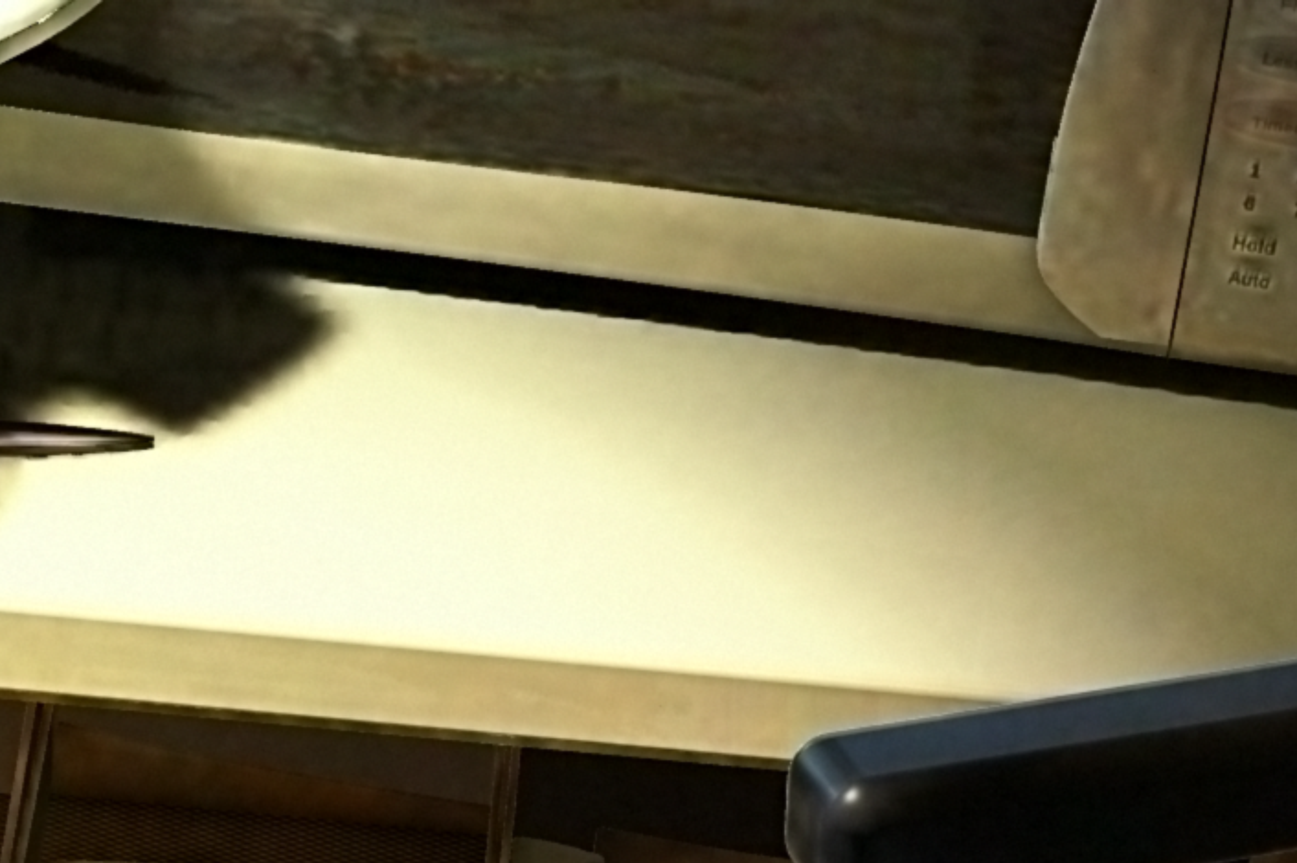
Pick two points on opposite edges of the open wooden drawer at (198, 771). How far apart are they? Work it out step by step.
Actual size ≈ 12.8 cm
Edge pixels: (53, 757), (433, 795)
Size in pixels = √((433 − 53)² + (795 − 757)²) = 382 px
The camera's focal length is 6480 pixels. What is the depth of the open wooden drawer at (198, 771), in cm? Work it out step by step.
Depth = focal length × actual size ÷ size in pixels = 6480 × 12.8 ÷ 382 = 217.1 cm
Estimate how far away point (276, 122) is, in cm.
202.1
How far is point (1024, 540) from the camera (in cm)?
199.8
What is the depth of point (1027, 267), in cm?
202.2
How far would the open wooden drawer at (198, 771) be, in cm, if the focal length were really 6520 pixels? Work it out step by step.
Depth = focal length × actual size ÷ size in pixels = 6520 × 12.8 ÷ 382 = 218.5 cm
